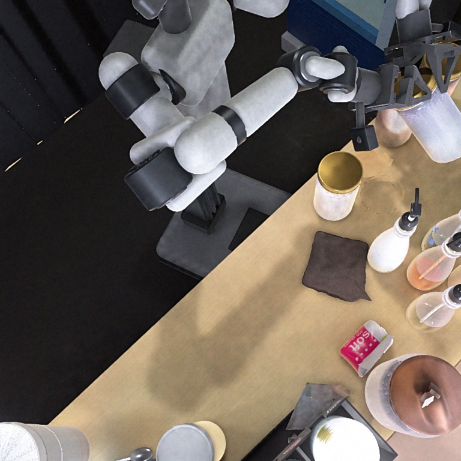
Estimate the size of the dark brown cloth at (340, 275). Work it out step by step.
Actual span ≈ 13.9 cm
Edges: (335, 297), (349, 238)
Span in the image = √((349 − 335)² + (297 − 238)²) = 61 px
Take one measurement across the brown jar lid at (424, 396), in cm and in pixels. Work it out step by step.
Actual span ≈ 11.9 cm
Edges: (424, 354), (424, 433)
Span in the image = 433 − 354 = 79 px
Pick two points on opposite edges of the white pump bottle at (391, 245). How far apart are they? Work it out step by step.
Actual span ≈ 6.4 cm
Edges: (377, 237), (406, 254)
Span in the image = √((406 − 377)² + (254 − 237)²) = 34 px
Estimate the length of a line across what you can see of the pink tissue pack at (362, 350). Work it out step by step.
Actual span ≈ 9.8 cm
Edges: (350, 364), (383, 328)
Span in the image = √((383 − 350)² + (364 − 328)²) = 49 px
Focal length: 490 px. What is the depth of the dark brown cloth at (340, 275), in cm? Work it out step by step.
Distance from the camera = focal length × actual span / span in the image = 490 × 13.9 / 61 = 111.7 cm
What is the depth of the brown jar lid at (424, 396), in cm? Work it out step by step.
Distance from the camera = focal length × actual span / span in the image = 490 × 11.9 / 79 = 73.8 cm
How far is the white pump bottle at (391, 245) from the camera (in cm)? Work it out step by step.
Distance from the camera = focal length × actual span / span in the image = 490 × 6.4 / 34 = 92.2 cm
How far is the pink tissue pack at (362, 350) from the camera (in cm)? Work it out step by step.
Distance from the camera = focal length × actual span / span in the image = 490 × 9.8 / 49 = 98.0 cm
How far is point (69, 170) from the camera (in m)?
2.394
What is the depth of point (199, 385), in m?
1.028
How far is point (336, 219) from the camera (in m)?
1.107
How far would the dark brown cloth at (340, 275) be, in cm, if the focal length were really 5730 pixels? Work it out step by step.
Distance from the camera = focal length × actual span / span in the image = 5730 × 13.9 / 61 = 1305.7 cm
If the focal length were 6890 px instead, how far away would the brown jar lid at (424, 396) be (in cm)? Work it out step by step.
Distance from the camera = focal length × actual span / span in the image = 6890 × 11.9 / 79 = 1037.9 cm
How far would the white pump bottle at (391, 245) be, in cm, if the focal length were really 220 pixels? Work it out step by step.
Distance from the camera = focal length × actual span / span in the image = 220 × 6.4 / 34 = 41.4 cm
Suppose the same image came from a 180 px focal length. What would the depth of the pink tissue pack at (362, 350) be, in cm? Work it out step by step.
Distance from the camera = focal length × actual span / span in the image = 180 × 9.8 / 49 = 36.0 cm
